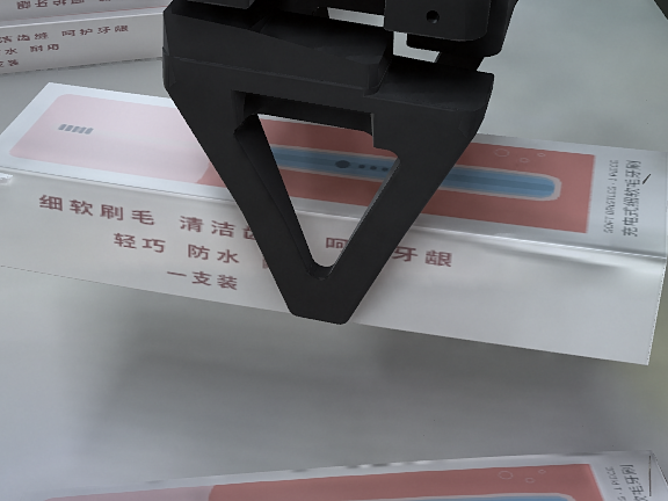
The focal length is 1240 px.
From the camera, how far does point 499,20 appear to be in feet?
0.851

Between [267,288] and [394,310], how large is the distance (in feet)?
0.106

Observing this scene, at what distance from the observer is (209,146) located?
27.0cm

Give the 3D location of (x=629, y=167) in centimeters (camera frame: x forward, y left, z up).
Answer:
(31.3, -7.4, 2.1)

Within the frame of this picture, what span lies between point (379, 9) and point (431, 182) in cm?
7.3

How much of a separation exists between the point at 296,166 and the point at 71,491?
4.18 inches

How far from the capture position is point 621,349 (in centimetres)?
29.3

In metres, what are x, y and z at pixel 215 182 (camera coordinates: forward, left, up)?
(0.307, 0.029, 0.017)

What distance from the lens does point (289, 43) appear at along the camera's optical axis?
246mm

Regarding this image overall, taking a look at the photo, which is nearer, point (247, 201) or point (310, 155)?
point (247, 201)

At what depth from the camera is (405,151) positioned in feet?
0.839

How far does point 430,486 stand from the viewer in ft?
1.067

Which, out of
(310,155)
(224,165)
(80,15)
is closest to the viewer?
(224,165)

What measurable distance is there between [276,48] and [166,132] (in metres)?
0.087

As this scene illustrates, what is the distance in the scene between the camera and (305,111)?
26.4cm

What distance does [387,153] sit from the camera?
320mm

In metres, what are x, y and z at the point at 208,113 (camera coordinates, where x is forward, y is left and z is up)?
(0.261, 0.027, 0.029)

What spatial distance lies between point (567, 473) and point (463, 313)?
62 mm

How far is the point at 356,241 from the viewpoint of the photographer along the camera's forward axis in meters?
0.284

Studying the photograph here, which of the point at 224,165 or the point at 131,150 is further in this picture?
the point at 131,150

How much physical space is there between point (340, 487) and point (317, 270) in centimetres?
6.4

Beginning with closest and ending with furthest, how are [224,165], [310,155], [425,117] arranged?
1. [425,117]
2. [224,165]
3. [310,155]
